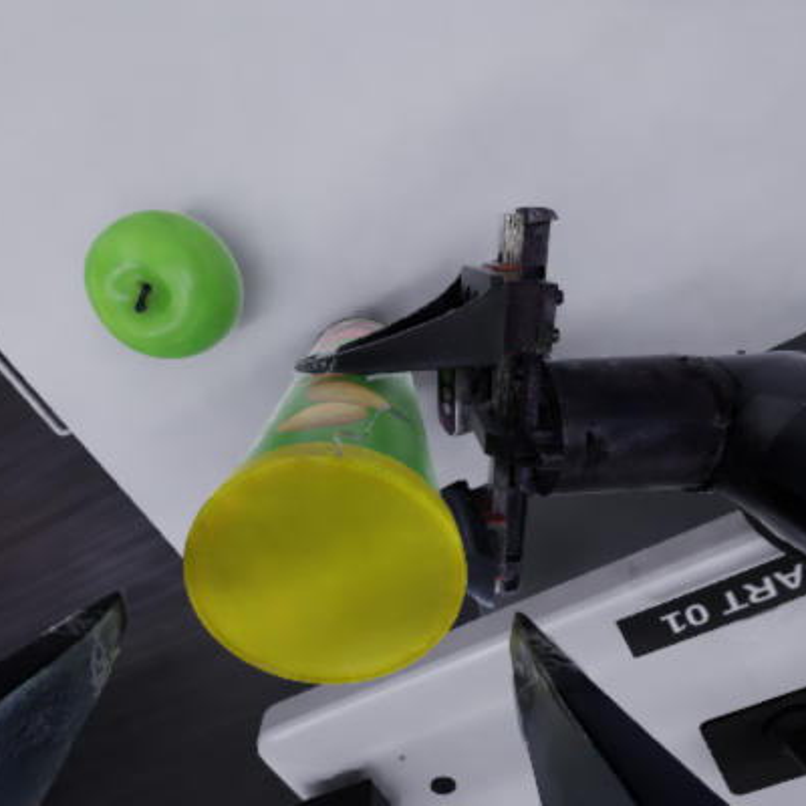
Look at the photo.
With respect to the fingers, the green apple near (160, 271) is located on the left.
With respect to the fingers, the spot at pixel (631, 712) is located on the right.
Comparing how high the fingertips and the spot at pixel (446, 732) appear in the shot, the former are higher.
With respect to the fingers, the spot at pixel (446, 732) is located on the right.
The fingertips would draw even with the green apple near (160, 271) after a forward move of 145 millimeters.
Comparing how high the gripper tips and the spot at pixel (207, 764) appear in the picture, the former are higher.
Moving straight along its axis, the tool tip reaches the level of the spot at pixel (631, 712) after 138 millimeters.
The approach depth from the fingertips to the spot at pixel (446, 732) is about 139 millimeters.
